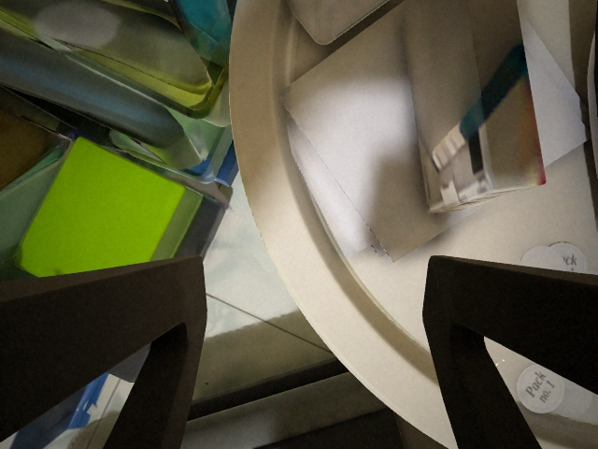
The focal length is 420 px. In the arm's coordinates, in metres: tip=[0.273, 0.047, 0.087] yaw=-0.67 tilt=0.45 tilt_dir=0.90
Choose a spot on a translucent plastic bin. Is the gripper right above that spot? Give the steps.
Translucent plastic bin: pixel (210, 110)
Where the gripper would land: (304, 271)
Offset right in the picture ~ -0.057 m
Offset up in the picture ~ 0.096 m
Picture right, in the arm's axes = (cos(yaw), sin(yaw)) = (cos(-0.67), sin(-0.67)) = (0.784, -0.621)
Picture up, in the arm's axes = (-sin(yaw), cos(yaw)) = (0.621, 0.784)
Move = offset right * picture right + offset up * picture up = -0.057 * (0.784, -0.621) + 0.096 * (0.621, 0.784) = (0.015, 0.111) m
New position = tip + move = (0.273, 0.047) + (0.015, 0.111) = (0.288, 0.158) m
Length of the move = sqrt(0.015**2 + 0.111**2) = 0.112 m
Lined up (within 0.02 m)? 0.112 >= 0.02, so no
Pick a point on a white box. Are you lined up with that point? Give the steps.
White box: pixel (489, 100)
Where the gripper would land: (304, 271)
Offset right in the picture ~ 0.066 m
Offset up in the picture ~ 0.064 m
Picture right, in the arm's axes = (cos(yaw), sin(yaw)) = (cos(-0.67), sin(-0.67)) = (0.784, -0.621)
Picture up, in the arm's axes = (-sin(yaw), cos(yaw)) = (0.621, 0.784)
Move = offset right * picture right + offset up * picture up = 0.066 * (0.784, -0.621) + 0.064 * (0.621, 0.784) = (0.091, 0.009) m
New position = tip + move = (0.273, 0.047) + (0.091, 0.009) = (0.364, 0.056) m
Length of the move = sqrt(0.091**2 + 0.009**2) = 0.091 m
Lined up (within 0.02 m)? 0.091 >= 0.02, so no
